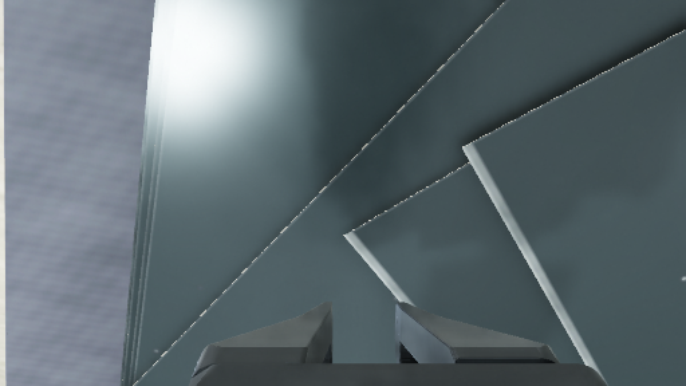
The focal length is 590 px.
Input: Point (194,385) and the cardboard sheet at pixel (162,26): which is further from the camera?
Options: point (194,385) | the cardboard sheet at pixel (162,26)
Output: the cardboard sheet at pixel (162,26)
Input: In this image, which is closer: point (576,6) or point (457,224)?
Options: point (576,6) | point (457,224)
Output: point (576,6)
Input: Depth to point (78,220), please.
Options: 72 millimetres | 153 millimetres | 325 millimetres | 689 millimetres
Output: 325 millimetres
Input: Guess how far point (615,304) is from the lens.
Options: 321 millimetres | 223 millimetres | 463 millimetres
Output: 223 millimetres
